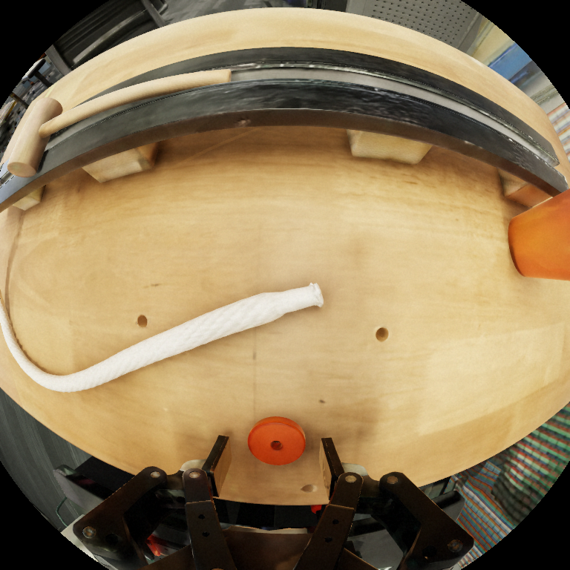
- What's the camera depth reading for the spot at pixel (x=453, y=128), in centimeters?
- 8 cm
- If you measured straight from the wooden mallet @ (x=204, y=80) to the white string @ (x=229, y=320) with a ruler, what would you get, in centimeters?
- 13 cm
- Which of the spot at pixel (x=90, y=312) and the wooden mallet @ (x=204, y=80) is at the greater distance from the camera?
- the spot at pixel (x=90, y=312)
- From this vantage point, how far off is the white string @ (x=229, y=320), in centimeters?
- 12 cm
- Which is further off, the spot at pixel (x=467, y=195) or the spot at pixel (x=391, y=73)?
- the spot at pixel (x=467, y=195)
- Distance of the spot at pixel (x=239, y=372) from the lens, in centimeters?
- 13 cm
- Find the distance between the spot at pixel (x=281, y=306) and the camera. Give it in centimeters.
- 12 cm
